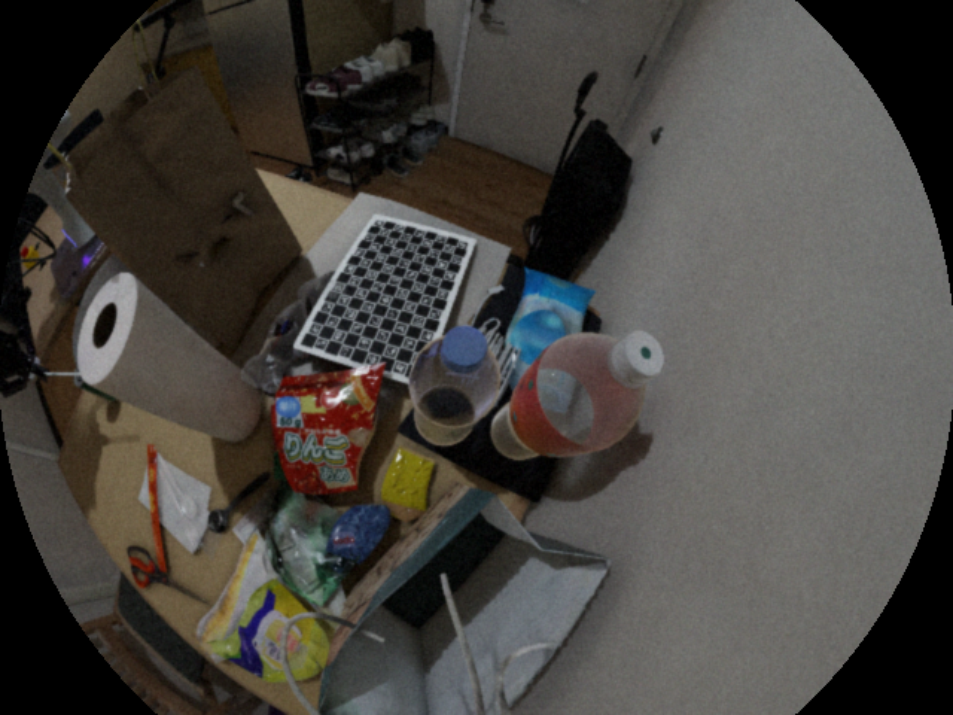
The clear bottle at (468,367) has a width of 3.3 in.
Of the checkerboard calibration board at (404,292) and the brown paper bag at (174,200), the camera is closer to the brown paper bag.
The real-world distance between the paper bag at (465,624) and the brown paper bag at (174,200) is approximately 23.9 in.
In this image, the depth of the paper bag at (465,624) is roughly 10.8 in.
